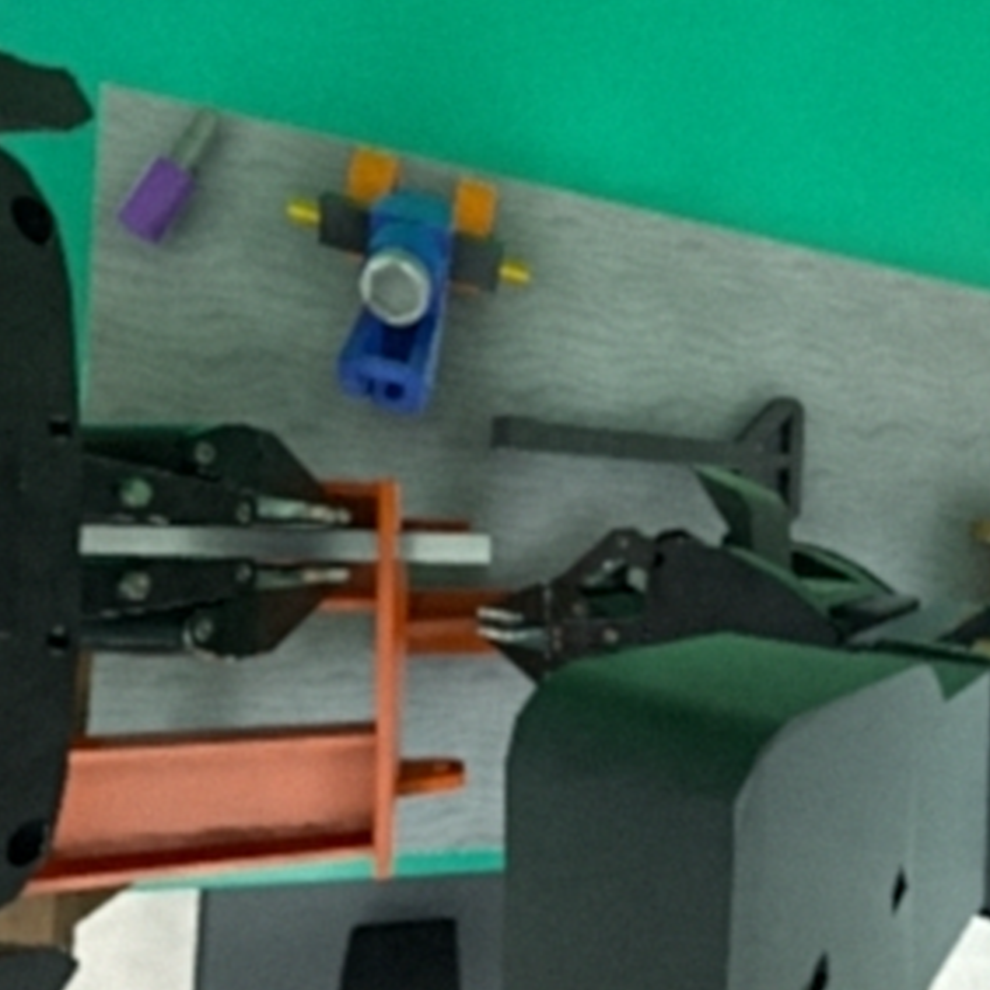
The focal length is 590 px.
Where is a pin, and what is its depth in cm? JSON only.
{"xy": [148, 222], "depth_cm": 22.0}
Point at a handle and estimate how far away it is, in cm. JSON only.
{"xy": [641, 449], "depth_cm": 26.5}
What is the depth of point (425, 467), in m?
0.262
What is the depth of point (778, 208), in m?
0.389
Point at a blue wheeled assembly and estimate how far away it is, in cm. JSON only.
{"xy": [400, 222], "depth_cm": 19.8}
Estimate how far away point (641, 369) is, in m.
0.286
